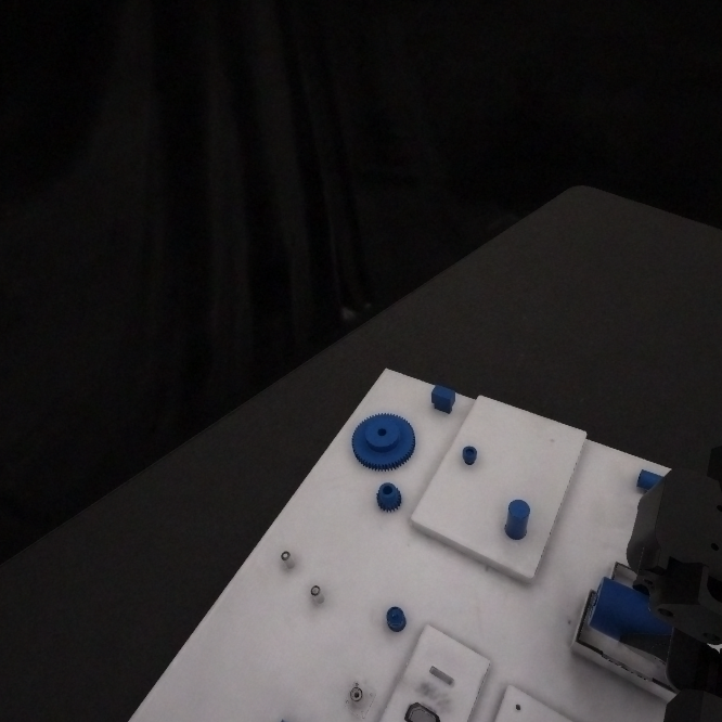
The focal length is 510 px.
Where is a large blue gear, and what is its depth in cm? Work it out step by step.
Pixel: (391, 439)
Endpoints: (352, 442), (414, 442)
Size in the image = 414 - 352 = 62 px
True size ≈ 6.1 cm
Distance from the camera = focal length * true size / size in the image = 510 * 6.1 / 62 = 50.2 cm
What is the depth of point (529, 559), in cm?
39.5
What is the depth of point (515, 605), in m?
0.39
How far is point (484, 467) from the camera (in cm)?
45.5
